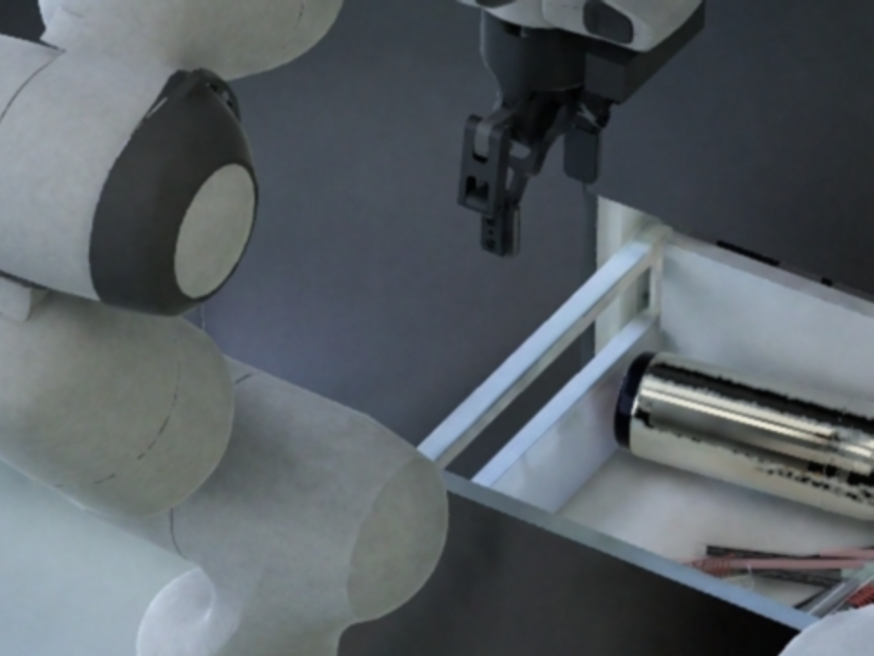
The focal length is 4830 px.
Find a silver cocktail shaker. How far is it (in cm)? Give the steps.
Position in the image: (820, 426)
Edge pixels: (738, 484), (765, 377)
Apparent size = √((765 - 738)² + (484 - 377)²) = 110 px
Physical size ≈ 7.1 cm
Depth = focal length × physical size / apparent size = 4830 × 7.1 / 110 = 311.8 cm
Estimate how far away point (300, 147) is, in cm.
326.5
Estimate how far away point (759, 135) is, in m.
3.02
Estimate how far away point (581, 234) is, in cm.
315.6
